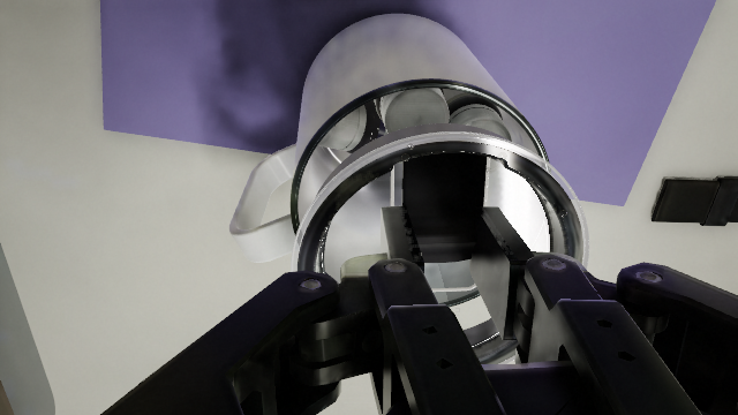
Operator: As seen in the photo, which lies farther from the camera: the white cup at pixel (374,53) or point (565,70)?
Robot: point (565,70)
Operator: As seen in the photo, which lies farther from the camera: point (404,15) or point (141,210)?
Robot: point (141,210)
Operator: As seen in the photo, which lies farther from the camera: point (83,191) or point (76,390)?
Robot: point (76,390)
Operator: Is point (434,306) at less than 200 mm from the camera? Yes or no?
Robot: yes
Operator: The white cup at pixel (374,53) and point (76,390): distance (mm)? Number only.
Robot: 283
